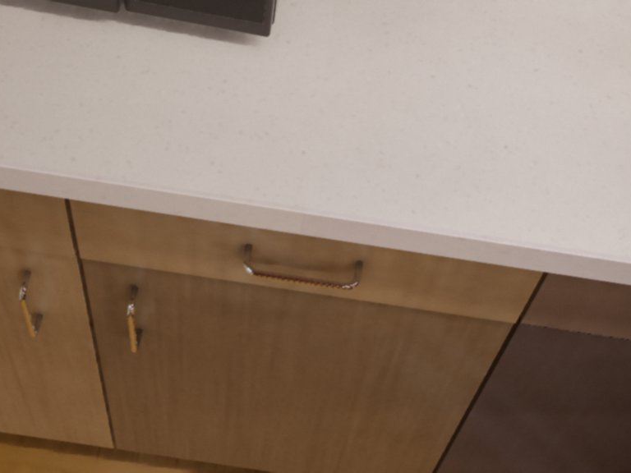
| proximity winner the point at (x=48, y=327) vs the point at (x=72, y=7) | the point at (x=72, y=7) |
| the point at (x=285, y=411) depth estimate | 143 cm |
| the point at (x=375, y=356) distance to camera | 126 cm |
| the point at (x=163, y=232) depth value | 107 cm |
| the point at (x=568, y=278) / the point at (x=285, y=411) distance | 49 cm |
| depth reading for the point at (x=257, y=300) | 117 cm |
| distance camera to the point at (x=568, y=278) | 105 cm |
